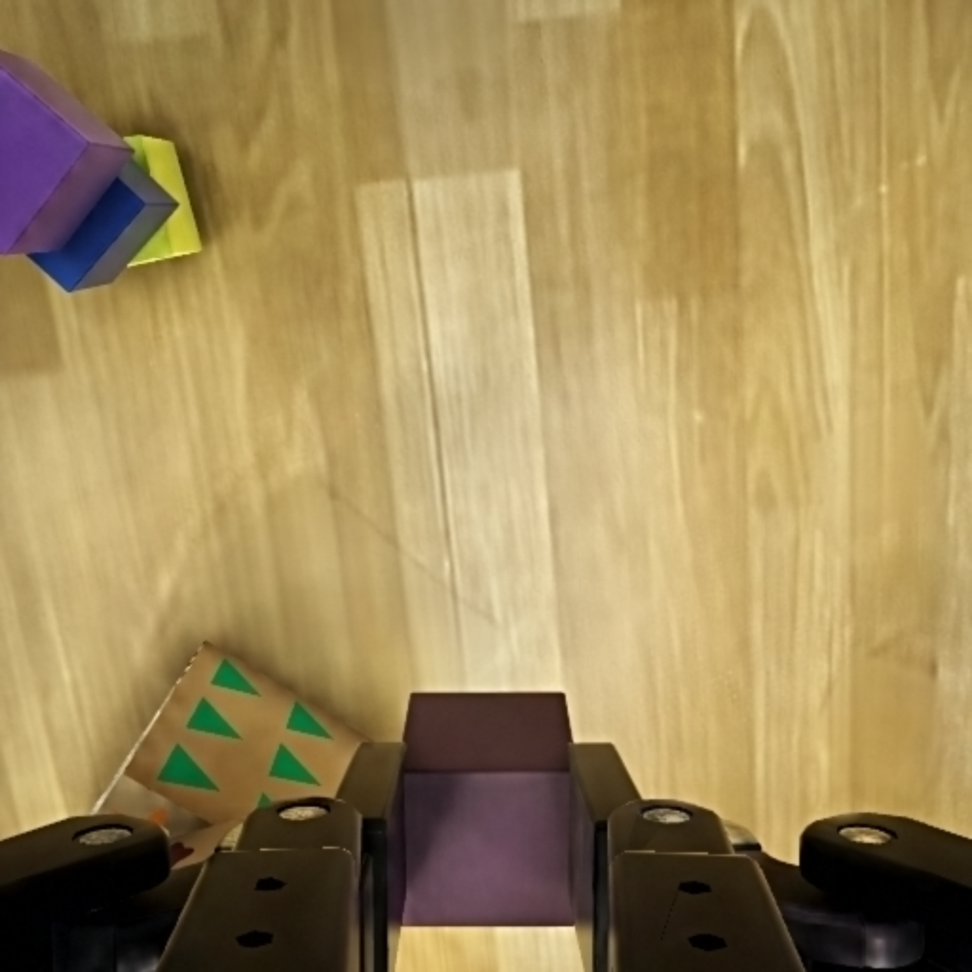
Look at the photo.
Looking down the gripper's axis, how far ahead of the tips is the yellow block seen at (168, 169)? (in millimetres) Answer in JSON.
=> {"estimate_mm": 89}
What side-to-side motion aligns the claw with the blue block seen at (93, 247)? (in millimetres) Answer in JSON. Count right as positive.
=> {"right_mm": -79}
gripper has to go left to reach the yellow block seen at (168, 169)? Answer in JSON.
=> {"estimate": true}
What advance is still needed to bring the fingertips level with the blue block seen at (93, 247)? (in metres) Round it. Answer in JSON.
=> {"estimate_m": 0.05}
